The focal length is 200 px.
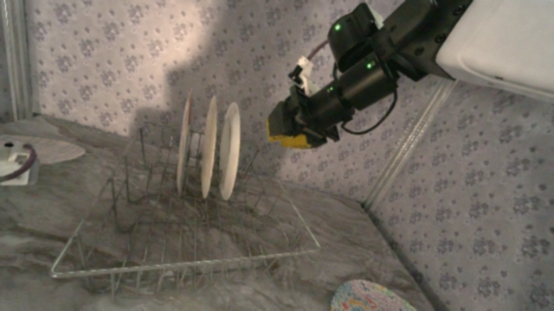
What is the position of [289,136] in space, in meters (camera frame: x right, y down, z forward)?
(0.019, -0.030, 0.311)

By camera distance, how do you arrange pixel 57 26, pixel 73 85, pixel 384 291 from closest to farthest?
pixel 384 291 < pixel 57 26 < pixel 73 85

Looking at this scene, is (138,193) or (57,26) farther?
(57,26)

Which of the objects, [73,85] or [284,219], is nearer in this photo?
[284,219]

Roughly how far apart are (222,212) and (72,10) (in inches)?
25.93

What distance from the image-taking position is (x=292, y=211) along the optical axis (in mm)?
618

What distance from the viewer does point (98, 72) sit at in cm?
59.7

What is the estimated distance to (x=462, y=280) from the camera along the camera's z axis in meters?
0.505

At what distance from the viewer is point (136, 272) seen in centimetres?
32.2

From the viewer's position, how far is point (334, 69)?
332 mm

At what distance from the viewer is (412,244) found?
0.650 metres

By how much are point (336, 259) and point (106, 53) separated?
0.837 m

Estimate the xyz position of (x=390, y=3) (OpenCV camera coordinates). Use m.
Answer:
(0.328, -0.437, 0.589)

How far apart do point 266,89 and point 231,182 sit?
0.353m

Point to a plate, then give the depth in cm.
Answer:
(182, 139), 37.5 cm

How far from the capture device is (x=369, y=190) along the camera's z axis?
0.856m

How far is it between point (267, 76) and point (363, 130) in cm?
39.2

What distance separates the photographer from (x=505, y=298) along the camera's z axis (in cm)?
42.9

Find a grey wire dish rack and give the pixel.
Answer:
(76, 231)
